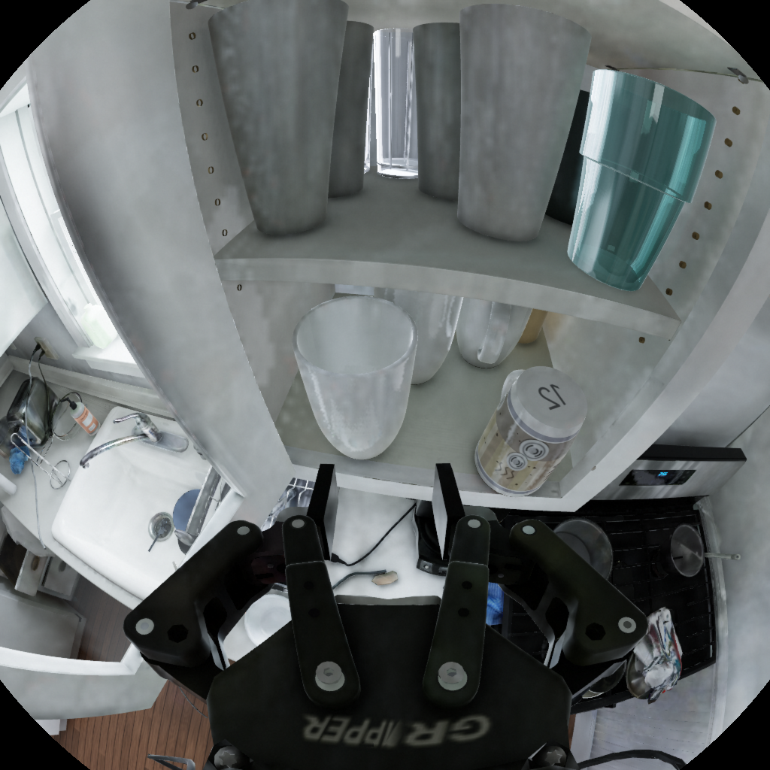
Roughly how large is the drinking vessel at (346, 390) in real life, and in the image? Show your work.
Real size ≈ 13.9 cm
Edges: (337, 449), (361, 295)
Size in pixels = √((361 - 337)² + (449 - 295)²) = 156 px
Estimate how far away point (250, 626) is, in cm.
56.5
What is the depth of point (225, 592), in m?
0.079
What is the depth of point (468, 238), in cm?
21.5
